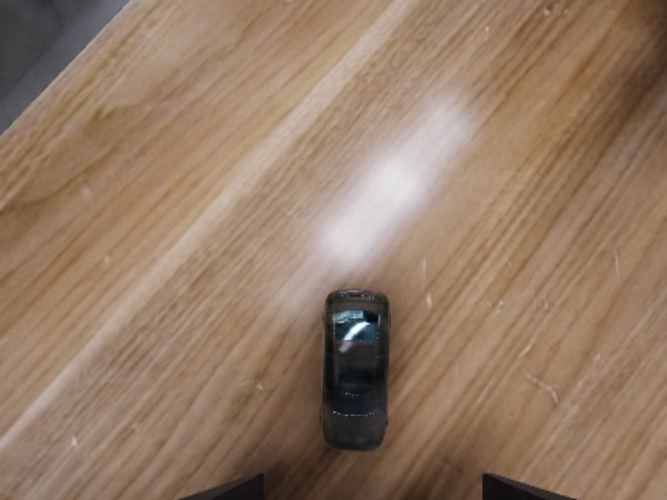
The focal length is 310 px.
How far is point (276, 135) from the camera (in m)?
0.161
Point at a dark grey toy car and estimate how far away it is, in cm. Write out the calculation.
Pixel: (355, 430)
Edge pixels: (352, 451), (357, 288)
Size in the image = √((357 - 352)² + (451 - 288)²) = 163 px
True size ≈ 7.2 cm
Depth = focal length · true size / size in the image = 310 · 7.2 / 163 = 13.7 cm
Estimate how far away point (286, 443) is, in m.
0.150
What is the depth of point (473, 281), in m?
0.156
